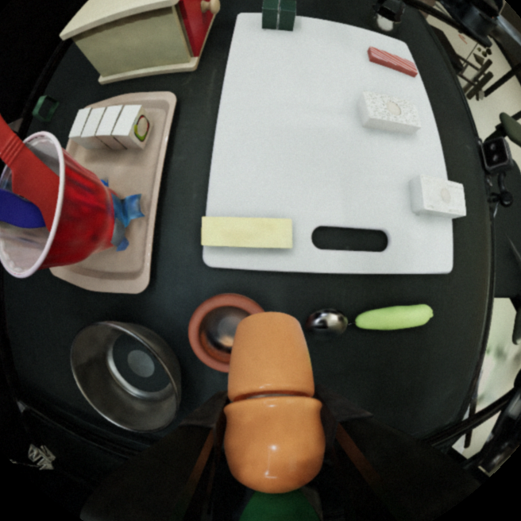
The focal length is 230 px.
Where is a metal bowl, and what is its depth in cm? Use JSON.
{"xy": [164, 409], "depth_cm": 17.2}
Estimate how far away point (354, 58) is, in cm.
23.0
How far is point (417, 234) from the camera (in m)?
0.205
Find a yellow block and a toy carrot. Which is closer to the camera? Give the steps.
Yellow block: at (211, 225), depth ~ 19.3 cm
Toy carrot: at (294, 452), depth ~ 4.9 cm
Depths: 4.9 < 19.3
Closer to the camera: toy carrot
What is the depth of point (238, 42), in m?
0.230
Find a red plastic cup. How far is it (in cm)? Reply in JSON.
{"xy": [89, 206], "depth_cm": 13.3}
